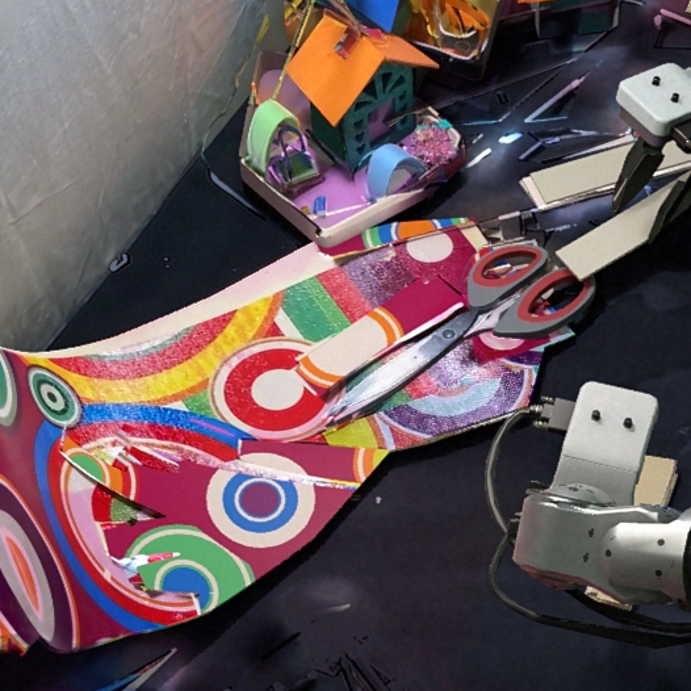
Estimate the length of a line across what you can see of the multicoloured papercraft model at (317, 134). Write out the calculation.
Real size ≈ 15.8 cm
Opposite edges: (261, 196), (404, 39)
Size in the image = √((404 − 261)² + (196 − 39)²) = 212 px
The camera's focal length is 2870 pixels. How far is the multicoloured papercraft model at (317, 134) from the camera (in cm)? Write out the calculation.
Depth = focal length × real size ÷ size in the image = 2870 × 15.8 ÷ 212 = 213.9 cm
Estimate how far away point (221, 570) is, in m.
1.893
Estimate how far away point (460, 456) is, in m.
1.982
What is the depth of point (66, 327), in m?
2.057
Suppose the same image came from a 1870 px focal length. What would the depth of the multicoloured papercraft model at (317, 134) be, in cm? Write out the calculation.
Depth = focal length × real size ÷ size in the image = 1870 × 15.8 ÷ 212 = 139.4 cm
